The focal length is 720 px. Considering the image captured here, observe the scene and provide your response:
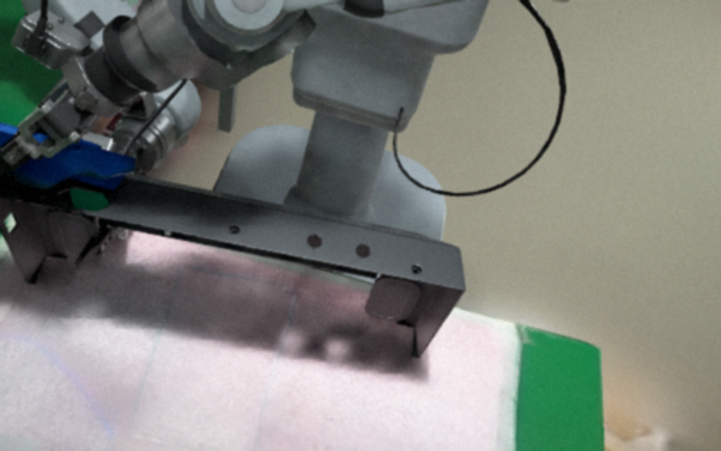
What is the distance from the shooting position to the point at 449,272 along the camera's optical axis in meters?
0.737

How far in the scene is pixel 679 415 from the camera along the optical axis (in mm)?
1873

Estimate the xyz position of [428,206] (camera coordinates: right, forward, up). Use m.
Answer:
(0.170, 1.797, 0.047)

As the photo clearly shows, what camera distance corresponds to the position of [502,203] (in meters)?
2.253

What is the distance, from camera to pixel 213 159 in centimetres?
213.1

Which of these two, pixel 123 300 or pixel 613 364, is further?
pixel 613 364

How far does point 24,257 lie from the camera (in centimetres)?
82.1

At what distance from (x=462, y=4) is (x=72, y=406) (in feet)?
2.197

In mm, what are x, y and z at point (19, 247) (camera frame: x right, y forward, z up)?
(-378, 799, -24)

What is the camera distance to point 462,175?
90.60 inches

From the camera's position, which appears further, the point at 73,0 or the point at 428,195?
the point at 428,195

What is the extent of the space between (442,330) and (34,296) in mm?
497

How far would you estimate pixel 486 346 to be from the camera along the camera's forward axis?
3.038 feet

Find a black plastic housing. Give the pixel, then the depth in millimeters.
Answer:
(175, 213), 717 millimeters

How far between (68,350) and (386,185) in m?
1.098

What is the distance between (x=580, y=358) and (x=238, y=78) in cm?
61.7

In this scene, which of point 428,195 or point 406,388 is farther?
point 428,195

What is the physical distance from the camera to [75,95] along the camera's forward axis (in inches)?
23.47
